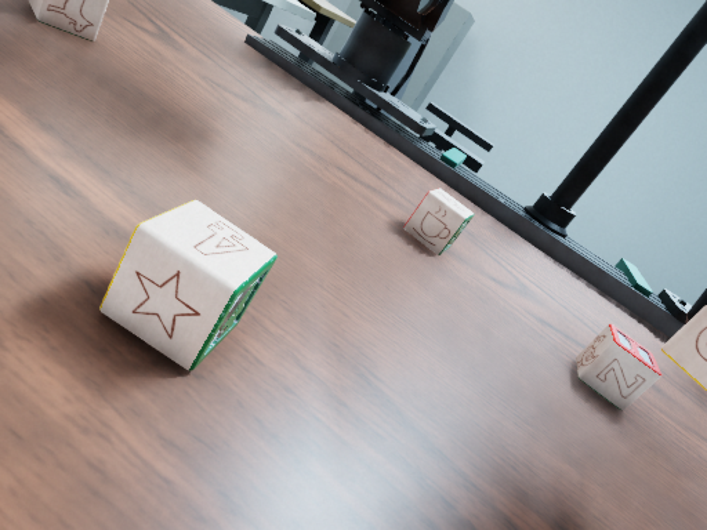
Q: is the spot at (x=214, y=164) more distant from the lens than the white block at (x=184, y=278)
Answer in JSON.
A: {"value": true}
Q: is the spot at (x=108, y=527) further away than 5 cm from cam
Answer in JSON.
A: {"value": true}
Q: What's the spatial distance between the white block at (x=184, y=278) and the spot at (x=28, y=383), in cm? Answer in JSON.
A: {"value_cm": 4.0}
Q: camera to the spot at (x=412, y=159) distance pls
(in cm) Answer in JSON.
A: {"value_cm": 54.5}
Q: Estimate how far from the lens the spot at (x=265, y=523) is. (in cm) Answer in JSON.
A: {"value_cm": 11.8}
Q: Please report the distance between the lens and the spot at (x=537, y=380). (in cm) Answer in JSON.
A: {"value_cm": 26.6}
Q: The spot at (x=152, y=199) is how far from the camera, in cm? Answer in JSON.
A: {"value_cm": 20.3}
